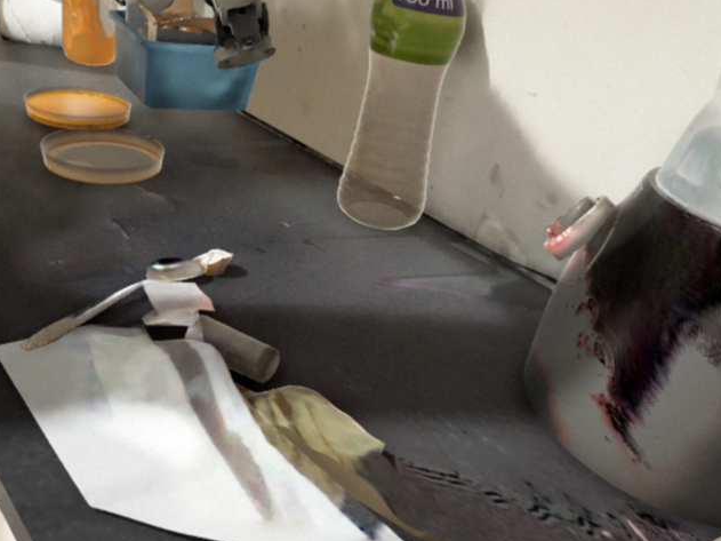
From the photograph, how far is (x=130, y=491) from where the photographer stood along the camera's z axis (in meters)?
0.309

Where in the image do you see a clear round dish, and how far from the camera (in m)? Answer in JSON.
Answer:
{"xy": [133, 164], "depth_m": 0.649}

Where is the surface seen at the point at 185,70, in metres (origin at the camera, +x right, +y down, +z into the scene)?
(-0.173, -0.198, 0.646)

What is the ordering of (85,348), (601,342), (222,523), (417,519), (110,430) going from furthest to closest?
(85,348) → (601,342) → (110,430) → (417,519) → (222,523)

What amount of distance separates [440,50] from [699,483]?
0.370 m

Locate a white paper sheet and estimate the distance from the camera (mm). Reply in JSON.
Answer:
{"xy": [187, 456], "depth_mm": 333}

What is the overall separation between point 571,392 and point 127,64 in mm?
565

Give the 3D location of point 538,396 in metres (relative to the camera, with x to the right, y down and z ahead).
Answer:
(0.114, 0.080, 0.416)

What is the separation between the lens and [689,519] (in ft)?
1.177

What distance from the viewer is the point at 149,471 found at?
0.321 meters

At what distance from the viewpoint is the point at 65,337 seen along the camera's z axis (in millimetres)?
397

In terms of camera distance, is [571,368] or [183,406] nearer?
[183,406]

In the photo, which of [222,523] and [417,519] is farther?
[417,519]

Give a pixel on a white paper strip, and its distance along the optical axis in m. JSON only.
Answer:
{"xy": [169, 300], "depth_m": 0.442}

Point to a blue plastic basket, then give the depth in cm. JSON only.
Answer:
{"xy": [182, 80], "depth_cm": 65.1}

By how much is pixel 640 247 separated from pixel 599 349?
0.061 meters

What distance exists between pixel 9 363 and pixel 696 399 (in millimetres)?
373

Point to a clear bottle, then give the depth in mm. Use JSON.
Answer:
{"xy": [401, 66], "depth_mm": 545}

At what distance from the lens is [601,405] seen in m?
0.368

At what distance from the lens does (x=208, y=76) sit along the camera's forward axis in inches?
26.05

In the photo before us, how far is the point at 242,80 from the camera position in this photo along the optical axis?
683mm

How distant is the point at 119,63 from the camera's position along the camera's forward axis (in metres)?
0.722
